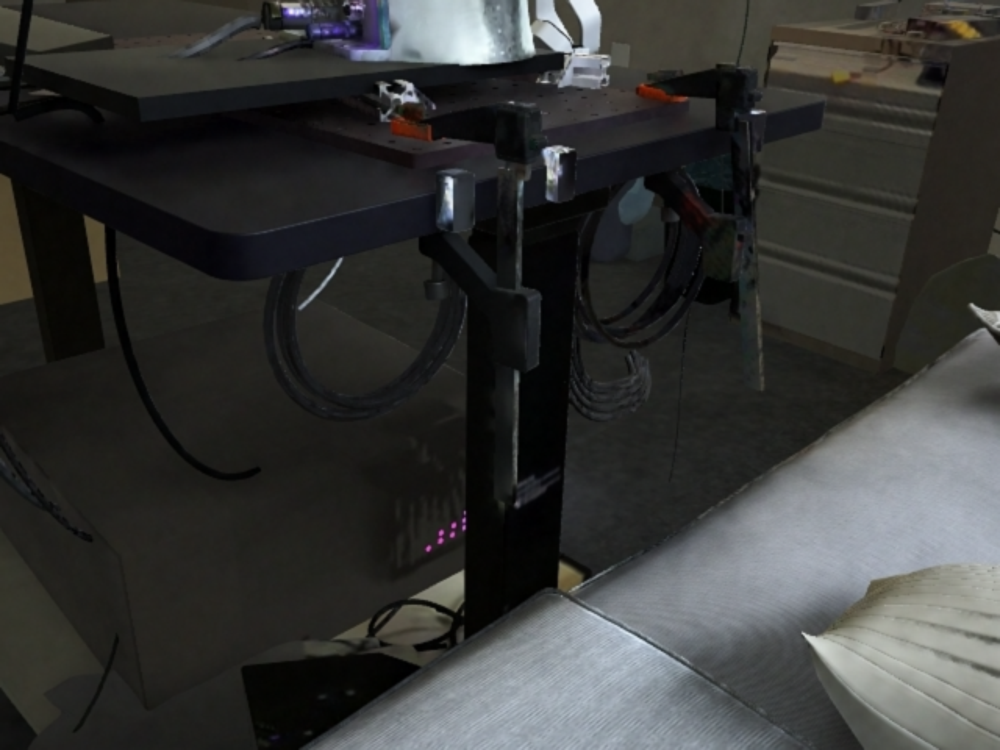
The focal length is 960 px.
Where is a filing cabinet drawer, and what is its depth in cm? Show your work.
Position in the image: (822, 264)
Opposite edges: (802, 334), (834, 203)
Apparent span = sqrt((834 - 802)**2 + (334 - 203)**2) = 135 px
True span ~ 30.7 cm
Distance from the camera = focal length * true span / apparent span = 960 * 30.7 / 135 = 218.3 cm
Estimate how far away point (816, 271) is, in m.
2.129
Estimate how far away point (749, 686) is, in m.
0.646
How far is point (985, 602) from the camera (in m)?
0.468
